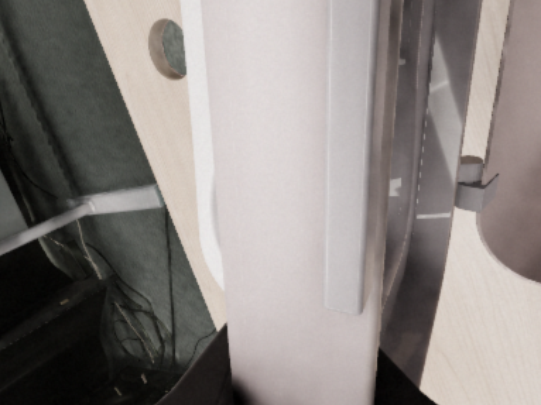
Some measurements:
estimated depth of the point at (223, 69)	0.06 metres
the point at (225, 357)-the point at (57, 141) closer to camera	the point at (225, 357)
camera-to-point at (68, 188) distance	1.91 metres
